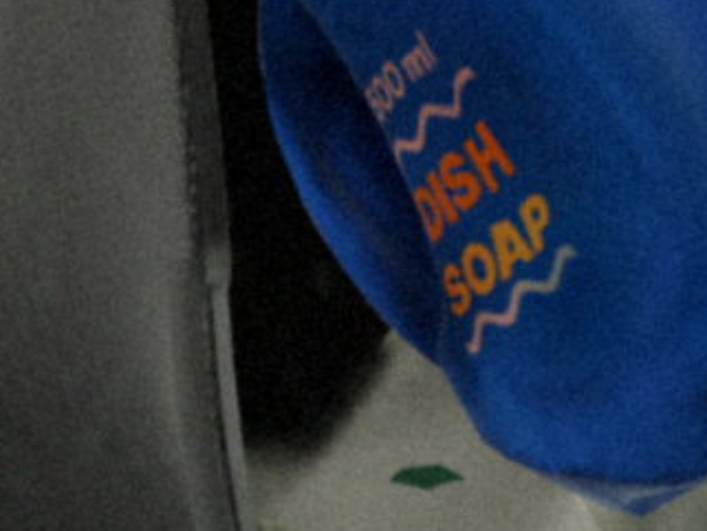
(1) Determine the distance from pixel (69,510) to the blue bottle at (538,208).
[A] 1.05 meters
[B] 1.85 meters
[C] 0.59 meters
[D] 0.34 meters
Solution: C
(2) What distance is the blue bottle at (538,208) from the camera at?
[A] 0.13 meters
[B] 0.25 meters
Solution: B
(3) Say which is more distant from the camera: pixel (606,318) or pixel (540,483).
[A] pixel (540,483)
[B] pixel (606,318)
Solution: A
(4) Of pixel (100,192) and pixel (613,384), which sits deeper in the scene?
[A] pixel (613,384)
[B] pixel (100,192)
Solution: B
(5) Depth reading at pixel (278,122)?
[A] 0.60 meters
[B] 1.27 meters
[C] 0.29 meters
[D] 0.14 meters
Solution: C
(6) Depth to pixel (49,512), please.
[A] 0.83 meters
[B] 0.41 meters
Solution: A
(7) How far does the camera sit from pixel (69,510)?
[A] 0.82 meters
[B] 0.41 meters
[C] 1.64 meters
[D] 3.30 meters
Solution: A
